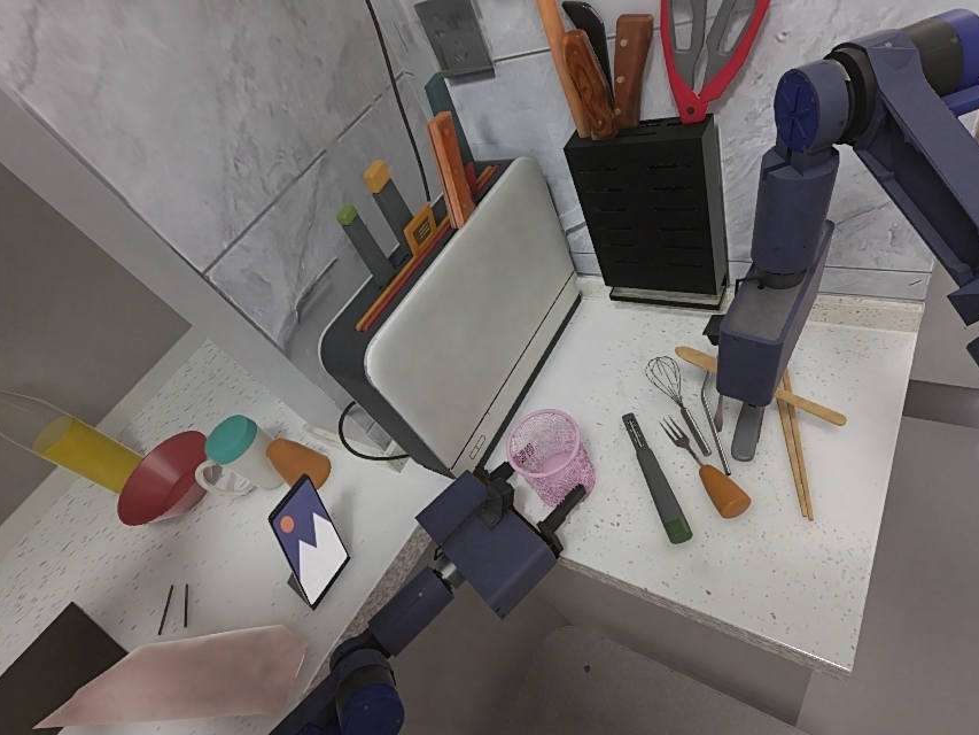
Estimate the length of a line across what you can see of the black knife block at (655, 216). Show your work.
Real span ≈ 15.6 cm
Endpoints: (585, 222), (720, 211)
Span in pixels = √((720 - 585)² + (222 - 211)²) = 135 px
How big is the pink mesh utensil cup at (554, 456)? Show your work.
Real span ≈ 12.0 cm
Endpoints: (521, 419), (588, 494)
Span in pixels = √((588 - 521)² + (494 - 419)²) = 101 px
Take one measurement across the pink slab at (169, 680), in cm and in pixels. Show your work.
Real span ≈ 9.5 cm
Endpoints: (167, 642), (172, 719)
Span in pixels = √((172 - 167)² + (719 - 642)²) = 77 px
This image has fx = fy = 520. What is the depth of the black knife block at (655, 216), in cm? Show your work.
Depth = focal length × real span / span in pixels = 520 × 15.6 / 135 = 60.1 cm
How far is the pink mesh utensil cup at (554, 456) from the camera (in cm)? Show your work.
Depth = focal length × real span / span in pixels = 520 × 12.0 / 101 = 61.8 cm
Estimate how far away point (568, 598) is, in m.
1.018
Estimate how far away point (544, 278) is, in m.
0.730
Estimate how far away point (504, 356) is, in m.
0.686
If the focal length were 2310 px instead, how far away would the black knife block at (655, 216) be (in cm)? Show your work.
Depth = focal length × real span / span in pixels = 2310 × 15.6 / 135 = 266.9 cm
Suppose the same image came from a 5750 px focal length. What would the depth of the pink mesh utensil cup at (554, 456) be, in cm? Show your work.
Depth = focal length × real span / span in pixels = 5750 × 12.0 / 101 = 683.2 cm
